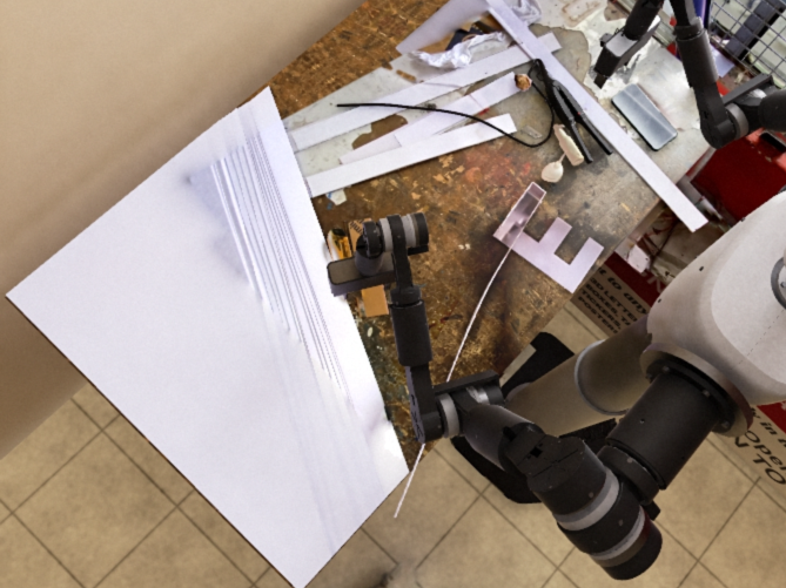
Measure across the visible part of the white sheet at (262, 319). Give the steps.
Real size ≈ 79.7 cm
Endpoints: (135, 188), (407, 468)
Apparent size = √((407 − 135)² + (468 − 188)²) = 390 px
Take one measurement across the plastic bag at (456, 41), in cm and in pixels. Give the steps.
Real size ≈ 14.0 cm
Endpoints: (433, 15), (471, 59)
Apparent size = √((471 − 433)² + (59 − 15)²) = 58 px
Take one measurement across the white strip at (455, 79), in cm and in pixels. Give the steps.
Real size ≈ 35.9 cm
Endpoints: (392, 104), (529, 50)
Apparent size = √((529 − 392)² + (104 − 50)²) = 147 px
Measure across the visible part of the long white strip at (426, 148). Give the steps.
Real size ≈ 43.7 cm
Endpoints: (309, 187), (492, 127)
Apparent size = √((492 − 309)² + (187 − 127)²) = 193 px
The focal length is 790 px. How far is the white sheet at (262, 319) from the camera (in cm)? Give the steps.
Distance = focal length × real size / apparent size = 790 × 79.7 / 390 = 161.4 cm
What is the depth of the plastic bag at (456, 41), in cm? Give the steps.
Distance = focal length × real size / apparent size = 790 × 14.0 / 58 = 190.7 cm
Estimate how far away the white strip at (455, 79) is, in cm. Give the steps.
Distance = focal length × real size / apparent size = 790 × 35.9 / 147 = 192.9 cm
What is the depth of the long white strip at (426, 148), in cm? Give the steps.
Distance = focal length × real size / apparent size = 790 × 43.7 / 193 = 178.9 cm
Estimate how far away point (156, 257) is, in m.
1.581
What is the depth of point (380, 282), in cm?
146.7
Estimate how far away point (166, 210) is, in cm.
161.1
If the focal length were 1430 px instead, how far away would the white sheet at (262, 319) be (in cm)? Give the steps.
Distance = focal length × real size / apparent size = 1430 × 79.7 / 390 = 292.2 cm
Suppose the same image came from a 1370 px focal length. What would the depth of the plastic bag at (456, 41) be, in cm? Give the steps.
Distance = focal length × real size / apparent size = 1370 × 14.0 / 58 = 330.7 cm
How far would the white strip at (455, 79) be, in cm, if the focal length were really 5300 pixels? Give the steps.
Distance = focal length × real size / apparent size = 5300 × 35.9 / 147 = 1294.4 cm
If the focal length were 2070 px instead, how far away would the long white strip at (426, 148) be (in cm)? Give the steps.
Distance = focal length × real size / apparent size = 2070 × 43.7 / 193 = 468.7 cm
